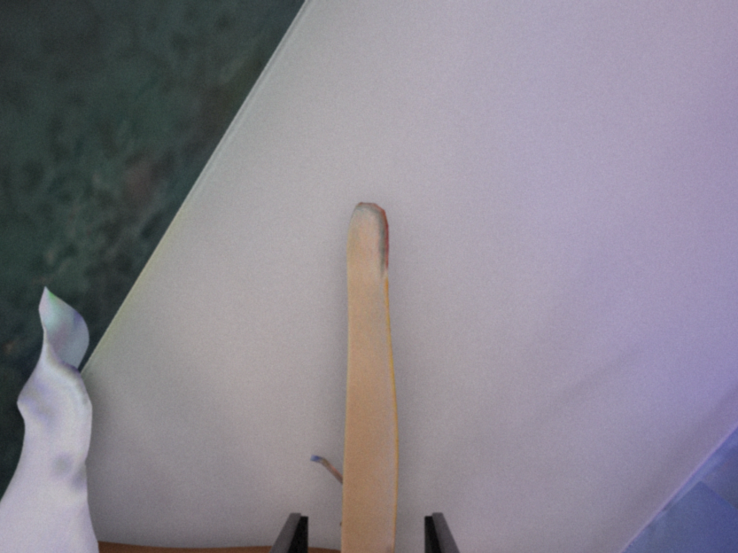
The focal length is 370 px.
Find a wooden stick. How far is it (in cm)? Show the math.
Position in the image: (364, 366)
Edge pixels: (346, 384), (395, 385)
Span in the image = √((395 - 346)² + (385 - 384)²) = 49 px
Actual span ≈ 1.7 cm
Depth = focal length × actual span / span in the image = 370 × 1.7 / 49 = 12.8 cm
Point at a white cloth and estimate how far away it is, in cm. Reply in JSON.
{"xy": [47, 520], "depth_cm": 13.9}
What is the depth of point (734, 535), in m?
0.243
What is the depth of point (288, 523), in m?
0.141
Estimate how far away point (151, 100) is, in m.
0.183
